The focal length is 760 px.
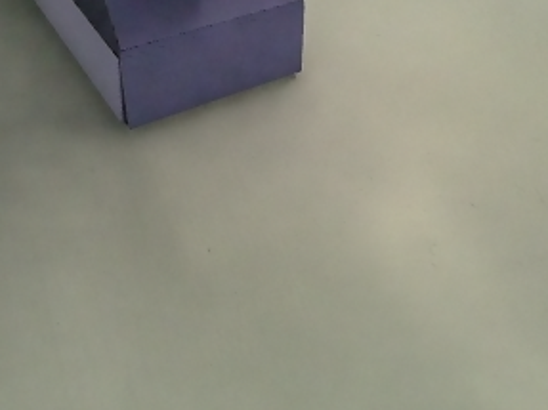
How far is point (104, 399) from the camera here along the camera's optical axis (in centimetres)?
27.7

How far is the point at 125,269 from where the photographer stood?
316mm

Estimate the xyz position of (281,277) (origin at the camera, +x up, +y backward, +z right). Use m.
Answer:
(-0.029, -0.317, 0.003)

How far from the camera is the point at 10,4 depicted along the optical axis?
0.445m

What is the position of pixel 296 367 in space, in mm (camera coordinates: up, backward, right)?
(-59, -289, 8)

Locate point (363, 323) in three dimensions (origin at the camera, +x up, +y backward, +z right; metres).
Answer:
(-0.045, -0.303, 0.035)

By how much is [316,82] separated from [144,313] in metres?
0.167

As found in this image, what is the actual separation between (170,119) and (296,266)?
109 mm

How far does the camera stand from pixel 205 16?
13.99 inches

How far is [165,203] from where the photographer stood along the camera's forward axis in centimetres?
34.2

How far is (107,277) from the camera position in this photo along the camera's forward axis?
313mm

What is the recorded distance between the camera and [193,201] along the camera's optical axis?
1.127 feet

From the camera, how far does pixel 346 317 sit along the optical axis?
12.00 inches

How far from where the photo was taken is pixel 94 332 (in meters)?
0.295
